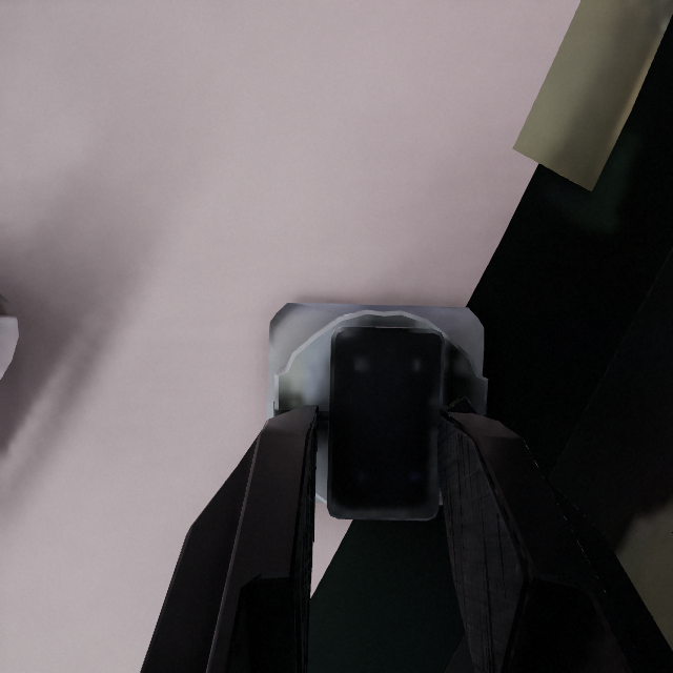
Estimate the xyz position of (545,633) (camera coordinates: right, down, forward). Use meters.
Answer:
(0.023, 0.032, 0.056)

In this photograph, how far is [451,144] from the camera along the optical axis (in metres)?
0.126

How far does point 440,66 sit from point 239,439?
0.338 feet

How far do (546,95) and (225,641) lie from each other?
0.132 m

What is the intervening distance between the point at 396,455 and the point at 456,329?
0.122 ft

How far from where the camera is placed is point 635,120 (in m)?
0.128

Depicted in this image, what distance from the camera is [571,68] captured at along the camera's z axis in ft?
0.414

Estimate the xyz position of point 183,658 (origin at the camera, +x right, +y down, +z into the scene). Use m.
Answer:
(-0.015, 0.032, 0.051)

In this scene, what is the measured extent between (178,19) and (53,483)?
0.116m

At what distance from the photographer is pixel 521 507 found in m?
0.062

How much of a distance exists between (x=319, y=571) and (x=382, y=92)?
119mm

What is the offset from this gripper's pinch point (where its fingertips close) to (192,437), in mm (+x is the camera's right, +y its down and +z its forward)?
(-45, 13, 22)

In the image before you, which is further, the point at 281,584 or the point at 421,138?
the point at 421,138

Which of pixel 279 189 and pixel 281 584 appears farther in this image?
pixel 279 189

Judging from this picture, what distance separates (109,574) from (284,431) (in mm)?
83

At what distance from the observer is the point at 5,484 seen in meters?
0.127

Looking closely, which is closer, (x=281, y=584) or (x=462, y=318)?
(x=281, y=584)

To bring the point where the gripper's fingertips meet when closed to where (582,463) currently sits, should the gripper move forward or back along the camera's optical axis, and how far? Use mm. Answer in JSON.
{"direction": "forward", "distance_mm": 24}

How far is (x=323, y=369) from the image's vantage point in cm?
10.9

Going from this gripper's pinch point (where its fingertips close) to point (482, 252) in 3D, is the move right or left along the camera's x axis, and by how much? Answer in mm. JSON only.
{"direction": "right", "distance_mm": 26}

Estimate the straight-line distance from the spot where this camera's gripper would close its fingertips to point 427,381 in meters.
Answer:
0.010

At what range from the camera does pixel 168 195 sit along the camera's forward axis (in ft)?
0.412

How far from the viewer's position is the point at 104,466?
0.419 feet

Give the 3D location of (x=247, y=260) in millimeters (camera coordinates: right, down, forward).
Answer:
(-22, -19, 127)

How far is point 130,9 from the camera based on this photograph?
124 millimetres
